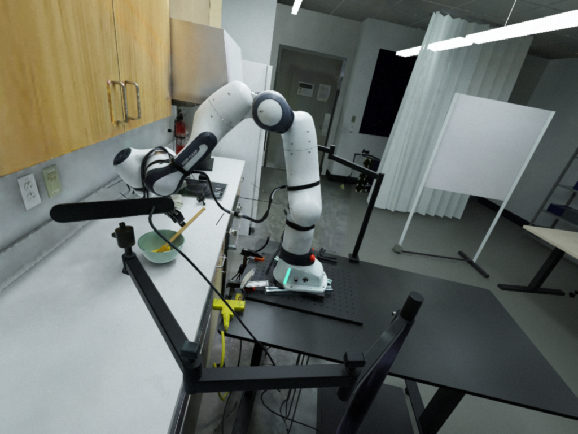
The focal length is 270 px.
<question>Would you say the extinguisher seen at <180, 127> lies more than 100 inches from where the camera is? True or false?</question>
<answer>false</answer>
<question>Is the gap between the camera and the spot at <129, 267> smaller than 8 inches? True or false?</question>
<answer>false</answer>
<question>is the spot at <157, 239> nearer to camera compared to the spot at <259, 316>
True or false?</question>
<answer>false</answer>
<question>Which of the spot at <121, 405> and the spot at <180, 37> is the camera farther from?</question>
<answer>the spot at <180, 37></answer>
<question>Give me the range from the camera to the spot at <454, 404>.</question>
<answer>approx. 50.3 inches</answer>
